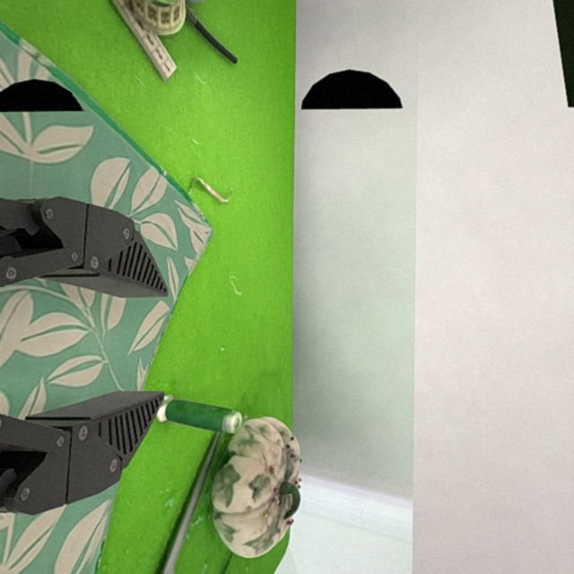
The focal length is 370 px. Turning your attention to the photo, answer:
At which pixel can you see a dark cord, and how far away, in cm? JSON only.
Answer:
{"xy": [192, 20], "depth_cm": 30.2}

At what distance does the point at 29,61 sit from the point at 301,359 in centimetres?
59.5

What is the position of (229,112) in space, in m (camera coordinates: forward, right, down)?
(0.363, -0.057, -0.173)

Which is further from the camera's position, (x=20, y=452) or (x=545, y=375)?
(x=545, y=375)

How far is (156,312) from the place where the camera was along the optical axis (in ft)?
0.896

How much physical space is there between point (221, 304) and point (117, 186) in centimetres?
15.1

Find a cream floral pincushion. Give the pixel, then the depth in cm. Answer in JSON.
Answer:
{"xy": [261, 452], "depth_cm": 34.9}

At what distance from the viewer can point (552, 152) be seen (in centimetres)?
51.1

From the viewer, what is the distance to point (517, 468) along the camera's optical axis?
56.8 centimetres

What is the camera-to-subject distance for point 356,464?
0.677m

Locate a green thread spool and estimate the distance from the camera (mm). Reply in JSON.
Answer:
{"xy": [223, 415], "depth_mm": 260}

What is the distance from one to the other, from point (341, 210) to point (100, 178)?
1.542ft

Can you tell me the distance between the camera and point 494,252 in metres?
0.552

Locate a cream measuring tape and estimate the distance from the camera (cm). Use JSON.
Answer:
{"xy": [148, 28], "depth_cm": 25.8}

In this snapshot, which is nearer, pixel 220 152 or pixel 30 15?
pixel 30 15

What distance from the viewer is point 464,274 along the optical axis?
0.572 meters

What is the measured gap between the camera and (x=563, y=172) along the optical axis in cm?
50.9

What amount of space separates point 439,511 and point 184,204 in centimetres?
65.3

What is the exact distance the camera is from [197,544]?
0.330 m

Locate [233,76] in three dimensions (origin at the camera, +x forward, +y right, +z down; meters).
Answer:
(0.369, -0.054, -0.212)
